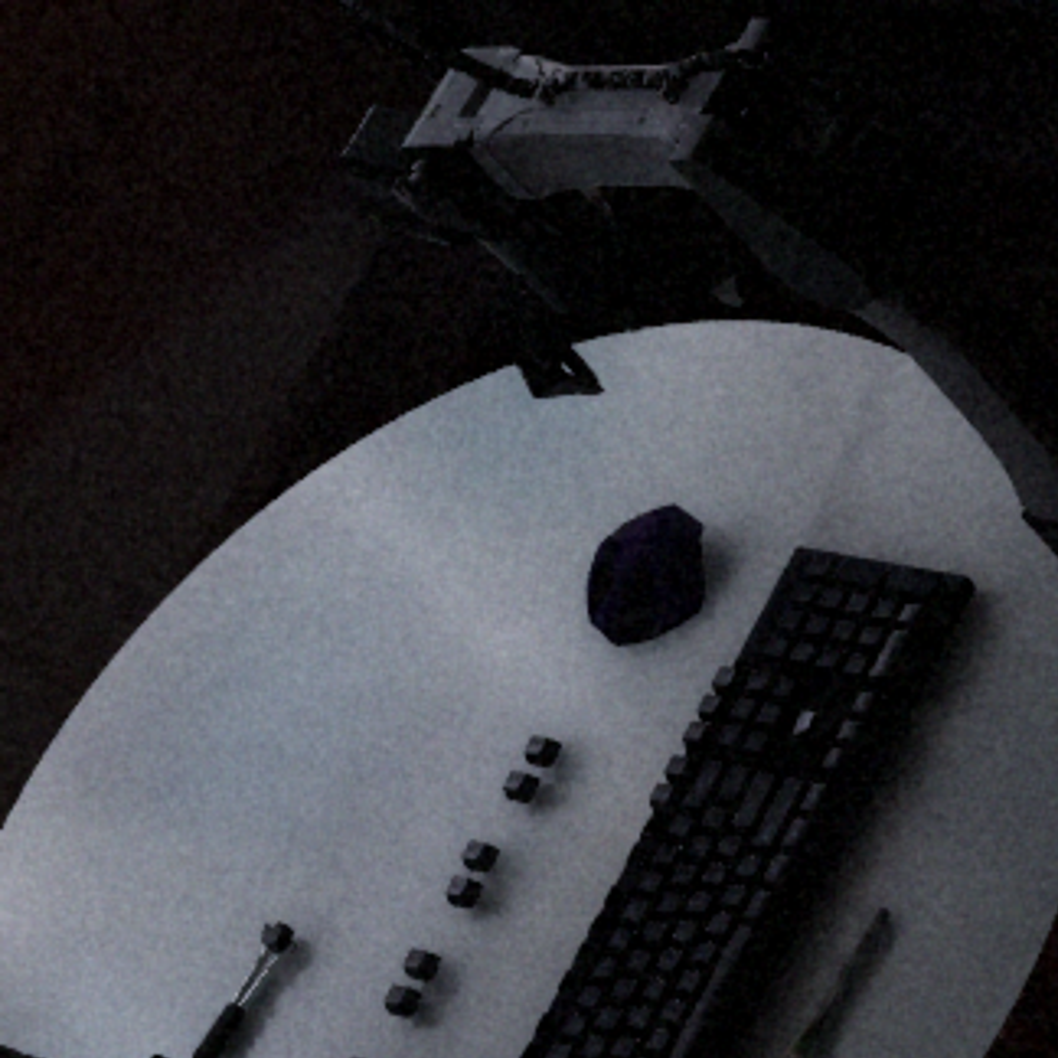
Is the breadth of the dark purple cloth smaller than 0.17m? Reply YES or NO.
YES
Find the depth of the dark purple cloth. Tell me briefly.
The dark purple cloth lies at roughly 2.99m from the camera.
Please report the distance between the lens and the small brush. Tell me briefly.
In this image, the depth of the small brush is roughly 2.74m.
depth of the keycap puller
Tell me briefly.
The keycap puller lies at roughly 2.95m from the camera.
